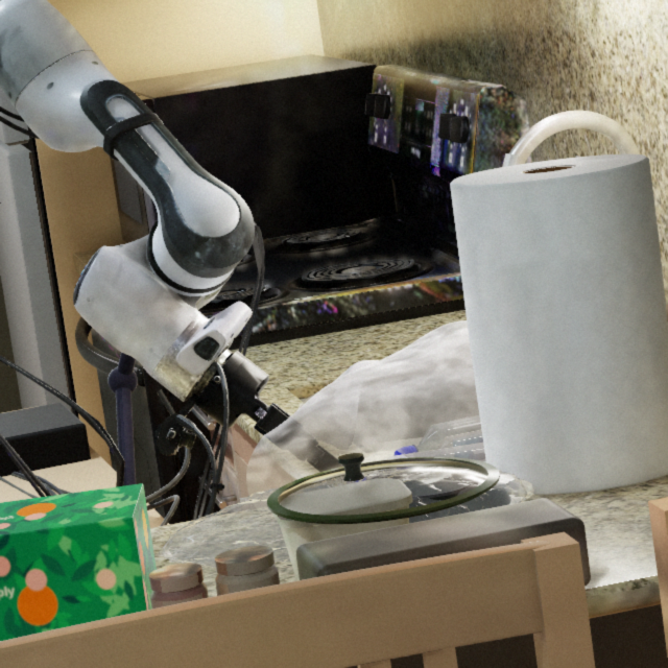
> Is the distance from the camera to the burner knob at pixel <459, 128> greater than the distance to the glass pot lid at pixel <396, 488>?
Yes.
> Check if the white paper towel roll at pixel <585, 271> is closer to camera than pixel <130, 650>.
No.
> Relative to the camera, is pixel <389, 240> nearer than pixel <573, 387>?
No.
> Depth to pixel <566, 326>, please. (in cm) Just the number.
228
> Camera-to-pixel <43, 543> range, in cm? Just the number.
204
